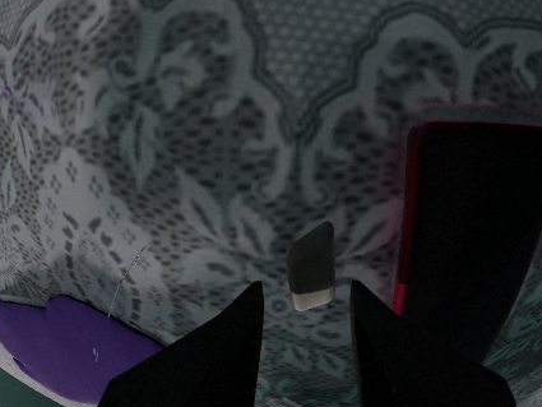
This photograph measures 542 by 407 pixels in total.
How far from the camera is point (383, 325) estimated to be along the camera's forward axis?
0.066 meters

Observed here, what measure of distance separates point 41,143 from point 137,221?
0.228ft

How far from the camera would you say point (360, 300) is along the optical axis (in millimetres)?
89

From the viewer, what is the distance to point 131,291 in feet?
0.478

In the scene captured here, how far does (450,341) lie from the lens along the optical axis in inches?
4.97

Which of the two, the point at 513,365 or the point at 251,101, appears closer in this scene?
the point at 251,101

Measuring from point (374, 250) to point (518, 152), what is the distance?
0.076m

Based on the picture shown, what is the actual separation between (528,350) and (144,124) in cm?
31.2

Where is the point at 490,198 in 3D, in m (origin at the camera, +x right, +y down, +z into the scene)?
(0.087, -0.003, 0.090)

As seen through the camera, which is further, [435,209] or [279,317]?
[279,317]

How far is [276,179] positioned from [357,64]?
0.171ft

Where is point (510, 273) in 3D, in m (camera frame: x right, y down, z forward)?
(0.119, 0.034, 0.103)

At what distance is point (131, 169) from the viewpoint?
0.113 metres

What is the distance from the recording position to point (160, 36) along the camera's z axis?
0.089 metres

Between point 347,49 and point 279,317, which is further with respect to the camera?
point 279,317

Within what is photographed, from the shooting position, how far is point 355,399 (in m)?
0.178

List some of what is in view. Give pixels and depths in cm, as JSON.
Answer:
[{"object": "black phone", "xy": [448, 190], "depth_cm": 9.1}, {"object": "purple cloth", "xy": [60, 334], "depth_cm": 16.9}]

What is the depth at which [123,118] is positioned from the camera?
4.09 inches
